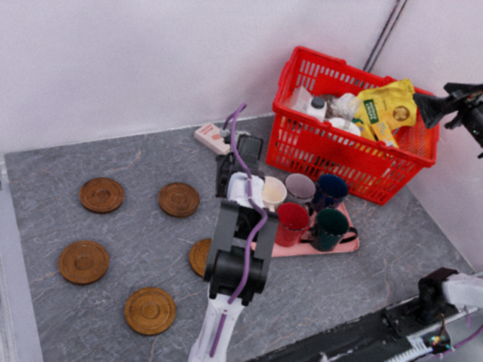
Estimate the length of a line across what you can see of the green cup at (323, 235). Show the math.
Actual size ≈ 11.6 cm
Opposite edges: (311, 246), (346, 217)
Size in the image = sqrt((346 - 311)^2 + (246 - 217)^2) = 45 px
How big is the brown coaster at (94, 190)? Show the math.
Actual size ≈ 10.9 cm
Opposite edges: (79, 195), (124, 195)
Size in the image = 124 - 79 = 45 px
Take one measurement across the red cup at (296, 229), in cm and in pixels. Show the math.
Actual size ≈ 10.4 cm
Opposite edges: (296, 244), (297, 203)
Size in the image = sqrt((297 - 296)^2 + (244 - 203)^2) = 41 px
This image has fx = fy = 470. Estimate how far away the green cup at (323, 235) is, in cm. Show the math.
Depth = focal length * actual size / size in the image = 470 * 11.6 / 45 = 121.2 cm
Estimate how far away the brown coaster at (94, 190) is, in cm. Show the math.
Depth = focal length * actual size / size in the image = 470 * 10.9 / 45 = 113.8 cm
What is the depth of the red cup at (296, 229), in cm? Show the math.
Depth = focal length * actual size / size in the image = 470 * 10.4 / 41 = 119.2 cm
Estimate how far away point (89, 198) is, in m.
1.18
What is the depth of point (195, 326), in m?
1.04
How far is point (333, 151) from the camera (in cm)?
128.5
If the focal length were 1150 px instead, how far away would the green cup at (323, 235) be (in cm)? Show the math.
Depth = focal length * actual size / size in the image = 1150 * 11.6 / 45 = 296.4 cm
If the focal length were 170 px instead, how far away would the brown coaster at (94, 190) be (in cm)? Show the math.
Depth = focal length * actual size / size in the image = 170 * 10.9 / 45 = 41.2 cm
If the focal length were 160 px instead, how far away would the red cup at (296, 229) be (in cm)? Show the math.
Depth = focal length * actual size / size in the image = 160 * 10.4 / 41 = 40.6 cm
